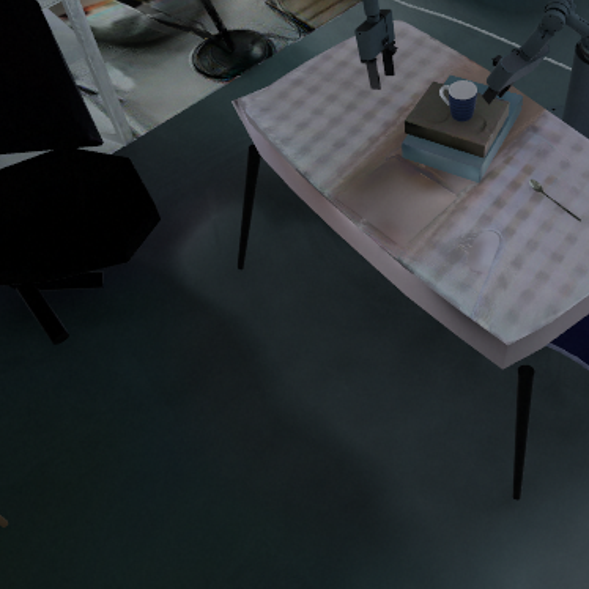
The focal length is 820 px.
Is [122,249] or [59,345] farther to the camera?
[59,345]

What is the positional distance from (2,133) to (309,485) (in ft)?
4.997

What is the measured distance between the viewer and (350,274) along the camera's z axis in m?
3.051

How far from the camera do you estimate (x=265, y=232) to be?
322.1 centimetres

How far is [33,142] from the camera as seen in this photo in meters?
2.834

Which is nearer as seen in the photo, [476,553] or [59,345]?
[476,553]

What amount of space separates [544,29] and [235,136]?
1.939 meters

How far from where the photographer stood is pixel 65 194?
2779mm

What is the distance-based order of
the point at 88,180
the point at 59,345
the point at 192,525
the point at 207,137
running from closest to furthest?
1. the point at 192,525
2. the point at 88,180
3. the point at 59,345
4. the point at 207,137

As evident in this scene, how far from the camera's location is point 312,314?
297.4 centimetres

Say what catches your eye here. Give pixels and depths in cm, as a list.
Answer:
- office chair (63,200): 276.1 cm
- blue mug (465,98): 221.6 cm
- black disc (232,62): 380.5 cm
- brown-grey box (444,128): 220.7 cm

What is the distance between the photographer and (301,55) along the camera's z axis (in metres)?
3.808

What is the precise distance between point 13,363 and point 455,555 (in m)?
1.665

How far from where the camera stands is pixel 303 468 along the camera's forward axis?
2.649 metres

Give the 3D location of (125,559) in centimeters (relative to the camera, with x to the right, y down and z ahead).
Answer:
(-50.1, 78.7, 256.8)

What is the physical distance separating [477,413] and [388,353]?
37.0cm

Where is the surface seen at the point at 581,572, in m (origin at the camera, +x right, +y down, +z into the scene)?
(0.819, 0.789, 2.354)

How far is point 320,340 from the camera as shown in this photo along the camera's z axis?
114.42 inches
